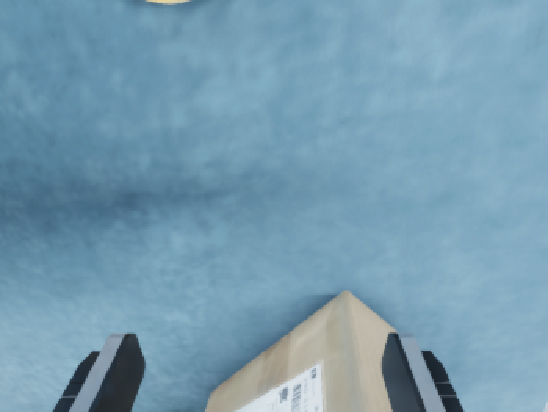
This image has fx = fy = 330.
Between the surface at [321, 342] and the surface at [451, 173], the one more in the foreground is the surface at [451, 173].
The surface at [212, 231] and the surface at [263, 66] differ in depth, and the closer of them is the surface at [263, 66].
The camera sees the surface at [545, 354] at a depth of 333 mm.
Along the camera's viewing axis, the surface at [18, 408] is 423 mm out.
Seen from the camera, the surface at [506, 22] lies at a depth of 198 mm.
